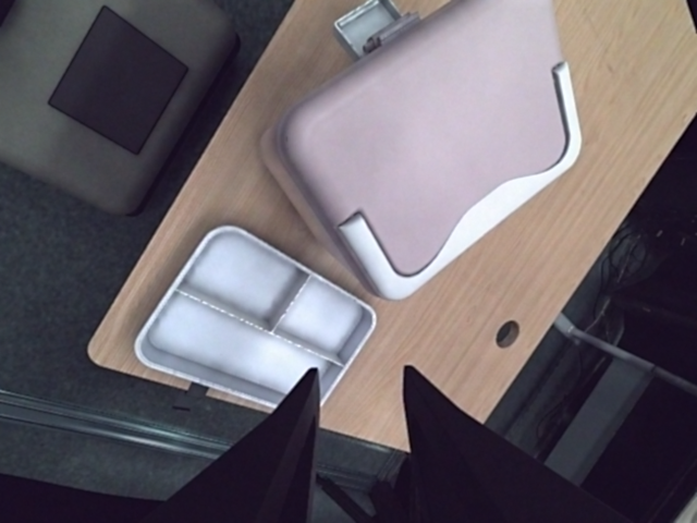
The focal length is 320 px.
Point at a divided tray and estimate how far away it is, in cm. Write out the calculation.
Position in the image: (257, 313)
Edges: (172, 283), (337, 382)
Span in pixels = sqrt((337 - 172)^2 + (382 - 283)^2) = 192 px
True span: about 22.0 cm
Distance = focal length * true span / span in pixels = 320 * 22.0 / 192 = 36.7 cm
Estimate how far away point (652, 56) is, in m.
0.469
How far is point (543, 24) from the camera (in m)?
0.211
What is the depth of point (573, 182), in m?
0.483
